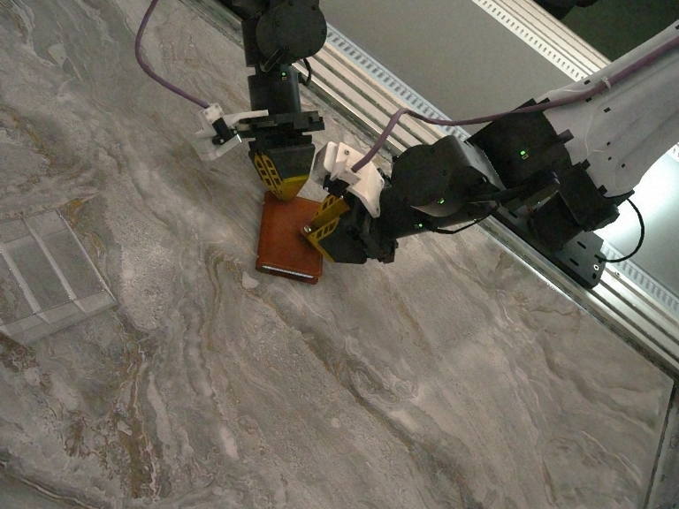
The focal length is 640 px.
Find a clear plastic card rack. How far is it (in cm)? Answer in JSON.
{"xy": [53, 262], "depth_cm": 60.4}
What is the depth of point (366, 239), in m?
0.651
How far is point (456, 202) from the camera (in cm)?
59.3
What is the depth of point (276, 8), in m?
0.628
